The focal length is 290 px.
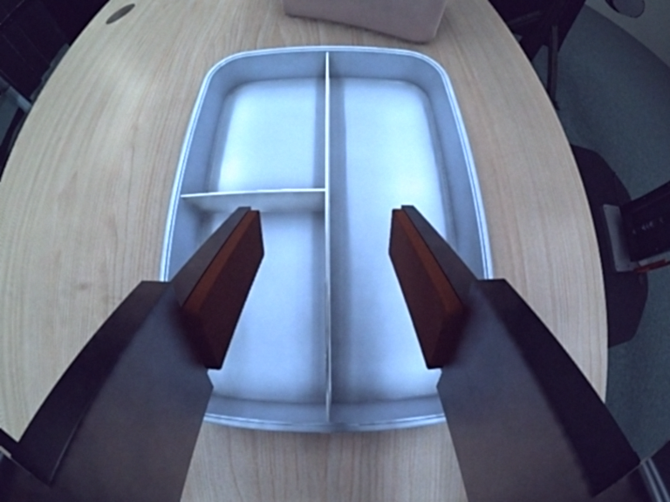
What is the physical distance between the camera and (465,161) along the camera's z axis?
0.138 m

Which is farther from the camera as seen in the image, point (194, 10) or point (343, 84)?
point (194, 10)

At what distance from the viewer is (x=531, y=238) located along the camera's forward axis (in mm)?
157

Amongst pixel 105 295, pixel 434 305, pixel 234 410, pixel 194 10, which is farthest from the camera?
pixel 194 10

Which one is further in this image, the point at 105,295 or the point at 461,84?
the point at 461,84

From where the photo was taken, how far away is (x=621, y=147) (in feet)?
3.146

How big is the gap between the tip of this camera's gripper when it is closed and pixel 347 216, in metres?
0.071

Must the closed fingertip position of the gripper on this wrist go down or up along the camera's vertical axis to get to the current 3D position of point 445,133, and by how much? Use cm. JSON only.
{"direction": "up", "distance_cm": 6.6}

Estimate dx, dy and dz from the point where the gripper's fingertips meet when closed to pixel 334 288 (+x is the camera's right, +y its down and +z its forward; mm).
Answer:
(2, 25, 60)

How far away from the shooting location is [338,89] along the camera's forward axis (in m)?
0.179

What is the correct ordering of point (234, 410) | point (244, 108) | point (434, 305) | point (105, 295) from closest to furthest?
point (434, 305) → point (234, 410) → point (105, 295) → point (244, 108)

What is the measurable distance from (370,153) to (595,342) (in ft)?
0.672

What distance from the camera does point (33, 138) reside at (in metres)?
0.182

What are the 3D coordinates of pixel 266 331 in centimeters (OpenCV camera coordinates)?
(-3.4, 4.1, 14.0)

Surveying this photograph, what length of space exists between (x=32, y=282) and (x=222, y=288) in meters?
0.245

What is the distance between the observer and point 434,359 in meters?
0.047

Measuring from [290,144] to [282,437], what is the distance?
16.7 centimetres

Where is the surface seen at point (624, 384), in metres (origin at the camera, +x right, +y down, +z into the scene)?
(1.191, 0.551, 0.672)

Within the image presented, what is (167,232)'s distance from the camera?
125mm

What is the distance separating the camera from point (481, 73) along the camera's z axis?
19.3cm

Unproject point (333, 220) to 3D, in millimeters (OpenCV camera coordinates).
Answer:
(-1, -17, 155)

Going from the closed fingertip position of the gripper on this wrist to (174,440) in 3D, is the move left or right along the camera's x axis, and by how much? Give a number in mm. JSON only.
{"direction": "left", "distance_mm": 21}

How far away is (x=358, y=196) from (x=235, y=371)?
4.51 inches

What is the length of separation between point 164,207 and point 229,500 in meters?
0.183

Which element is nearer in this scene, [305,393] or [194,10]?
[305,393]

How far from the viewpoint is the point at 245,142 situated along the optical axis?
0.167 metres

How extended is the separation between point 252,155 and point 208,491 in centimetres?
20.6
